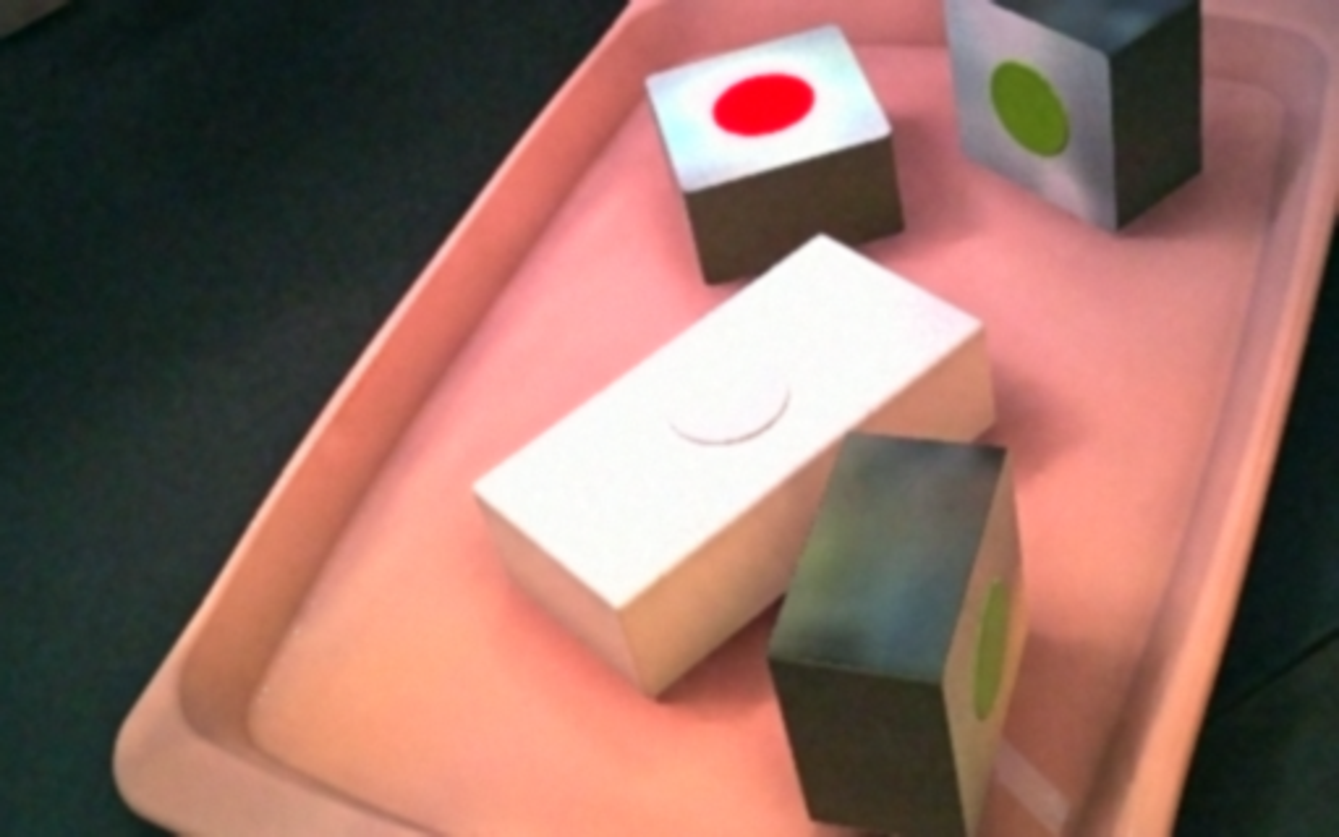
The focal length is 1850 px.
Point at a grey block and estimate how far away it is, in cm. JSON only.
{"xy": [924, 521], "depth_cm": 22.9}
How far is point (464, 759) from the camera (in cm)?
26.4
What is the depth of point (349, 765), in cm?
26.8
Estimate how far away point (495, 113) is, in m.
0.39
